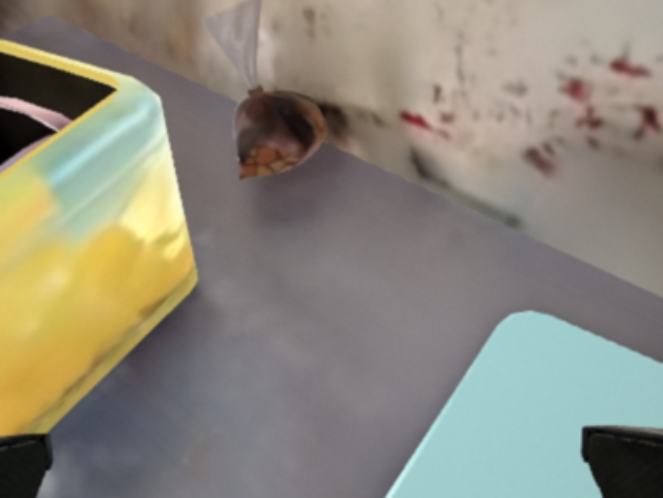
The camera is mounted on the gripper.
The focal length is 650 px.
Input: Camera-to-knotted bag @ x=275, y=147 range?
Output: 451 mm from the camera.
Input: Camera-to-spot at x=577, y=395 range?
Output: 335 mm from the camera.
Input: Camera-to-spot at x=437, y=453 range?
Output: 316 mm from the camera.
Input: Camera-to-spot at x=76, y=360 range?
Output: 346 mm from the camera.
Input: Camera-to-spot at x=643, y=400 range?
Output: 331 mm from the camera.
